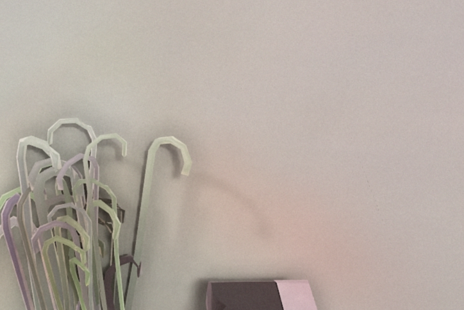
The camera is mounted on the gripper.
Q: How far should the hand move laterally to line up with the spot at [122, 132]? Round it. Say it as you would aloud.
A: Right one centimetre.
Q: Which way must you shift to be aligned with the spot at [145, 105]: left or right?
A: Right.
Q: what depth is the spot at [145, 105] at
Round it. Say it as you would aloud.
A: Fourteen centimetres.
